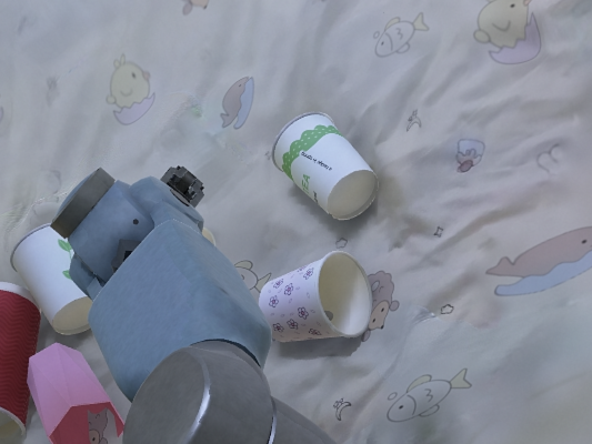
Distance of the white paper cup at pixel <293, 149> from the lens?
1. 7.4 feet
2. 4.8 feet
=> 1. 7.4 feet
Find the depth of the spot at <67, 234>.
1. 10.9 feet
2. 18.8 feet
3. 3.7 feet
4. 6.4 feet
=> 4. 6.4 feet
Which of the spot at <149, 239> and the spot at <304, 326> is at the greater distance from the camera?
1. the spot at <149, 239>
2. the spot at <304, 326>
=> 2. the spot at <304, 326>
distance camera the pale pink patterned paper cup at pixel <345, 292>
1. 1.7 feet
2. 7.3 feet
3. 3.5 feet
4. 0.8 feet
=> 2. 7.3 feet
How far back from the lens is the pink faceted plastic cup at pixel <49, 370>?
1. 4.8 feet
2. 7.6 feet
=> 2. 7.6 feet
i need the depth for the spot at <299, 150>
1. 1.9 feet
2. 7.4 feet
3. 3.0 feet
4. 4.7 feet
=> 2. 7.4 feet
